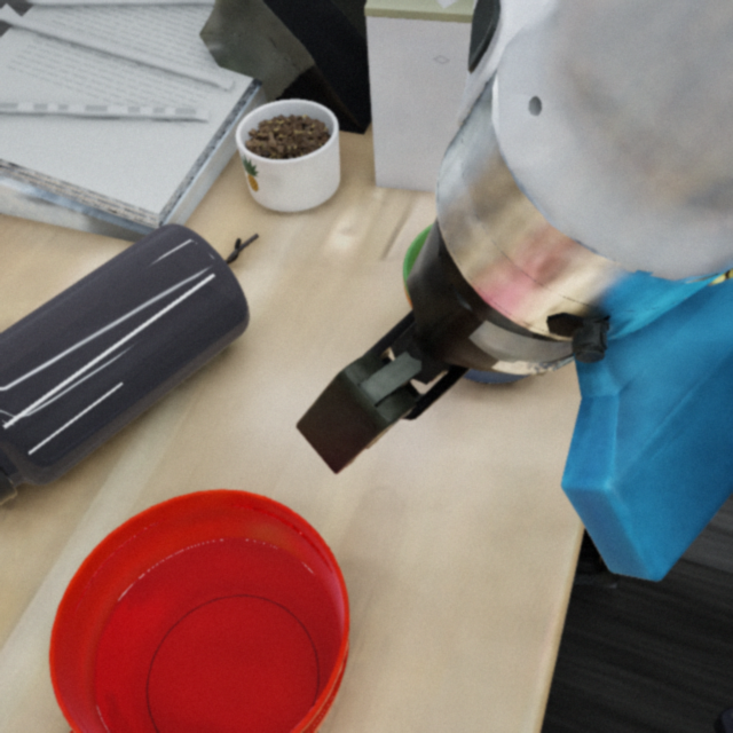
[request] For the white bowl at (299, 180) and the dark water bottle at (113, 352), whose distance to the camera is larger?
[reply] white bowl
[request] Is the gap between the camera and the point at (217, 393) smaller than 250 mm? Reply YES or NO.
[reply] NO.
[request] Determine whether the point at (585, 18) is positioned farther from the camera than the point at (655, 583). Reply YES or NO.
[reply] NO.
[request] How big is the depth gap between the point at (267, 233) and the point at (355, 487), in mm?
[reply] 151
